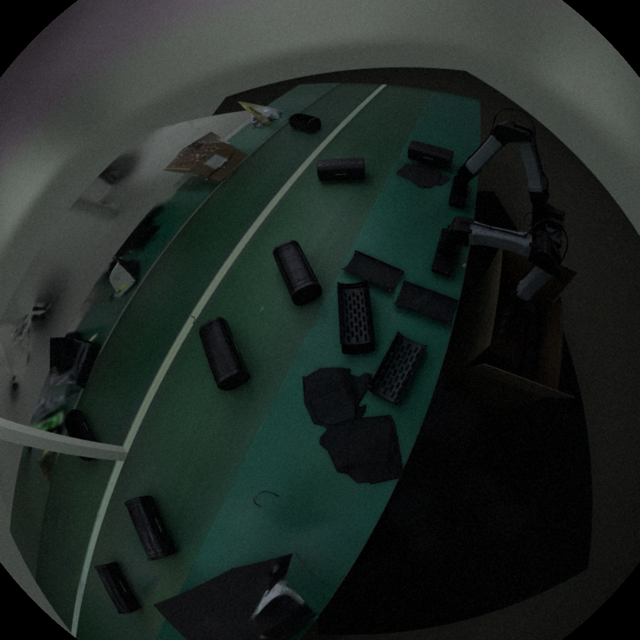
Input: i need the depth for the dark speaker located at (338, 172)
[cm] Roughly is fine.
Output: 107
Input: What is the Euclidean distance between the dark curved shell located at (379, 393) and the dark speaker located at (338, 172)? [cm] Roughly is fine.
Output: 91
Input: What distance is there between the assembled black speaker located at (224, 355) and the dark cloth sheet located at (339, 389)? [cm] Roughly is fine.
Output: 34
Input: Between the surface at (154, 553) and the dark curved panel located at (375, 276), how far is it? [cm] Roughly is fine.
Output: 112
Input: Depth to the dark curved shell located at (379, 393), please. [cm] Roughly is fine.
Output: 70
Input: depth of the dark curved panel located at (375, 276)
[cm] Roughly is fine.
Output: 87
